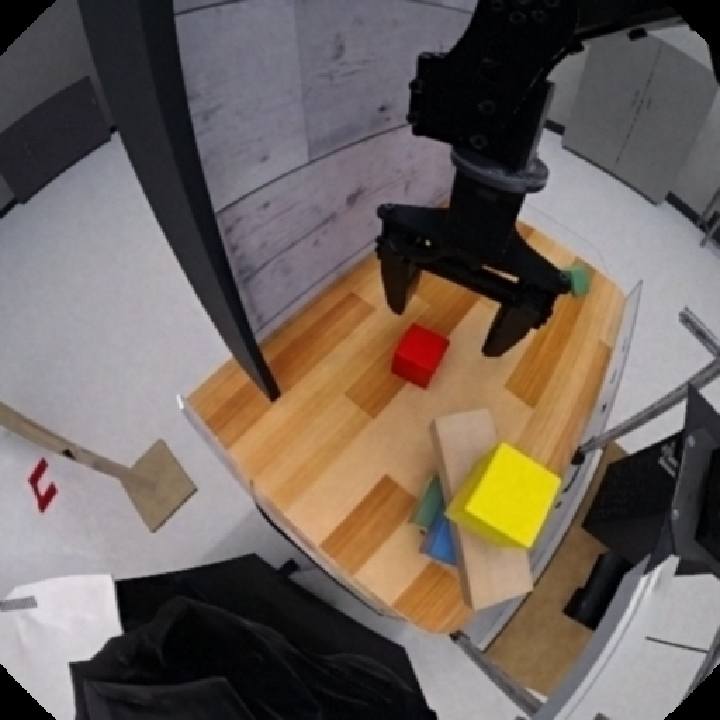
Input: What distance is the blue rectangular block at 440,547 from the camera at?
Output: 5.0 inches.
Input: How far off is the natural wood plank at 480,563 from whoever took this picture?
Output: 4.3 inches.
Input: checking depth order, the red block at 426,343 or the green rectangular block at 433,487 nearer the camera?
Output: The green rectangular block.
